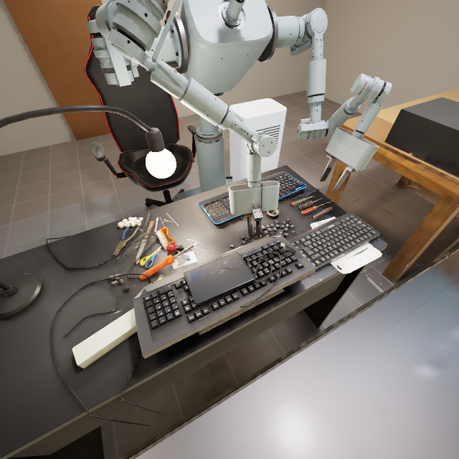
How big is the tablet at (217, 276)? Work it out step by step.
Real span ~ 16.8 cm
Opposite edges: (189, 289), (246, 264)
Apparent span = sqrt((246 - 189)**2 + (289 - 264)**2) = 62 px
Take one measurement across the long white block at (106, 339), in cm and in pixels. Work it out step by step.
Real span ~ 5.7 cm
Opposite edges: (100, 330), (113, 348)
Apparent span = sqrt((113 - 100)**2 + (348 - 330)**2) = 22 px
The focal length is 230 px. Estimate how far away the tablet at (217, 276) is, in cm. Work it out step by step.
Depth = focal length * real span / apparent span = 230 * 16.8 / 62 = 62.3 cm
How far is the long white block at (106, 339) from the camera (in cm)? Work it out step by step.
Depth = focal length * real span / apparent span = 230 * 5.7 / 22 = 59.6 cm
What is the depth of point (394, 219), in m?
2.004
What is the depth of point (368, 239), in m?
0.812
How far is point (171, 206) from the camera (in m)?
0.969
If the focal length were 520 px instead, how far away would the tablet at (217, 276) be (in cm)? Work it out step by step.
Depth = focal length * real span / apparent span = 520 * 16.8 / 62 = 140.9 cm
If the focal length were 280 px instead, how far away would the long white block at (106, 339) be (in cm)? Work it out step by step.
Depth = focal length * real span / apparent span = 280 * 5.7 / 22 = 72.5 cm
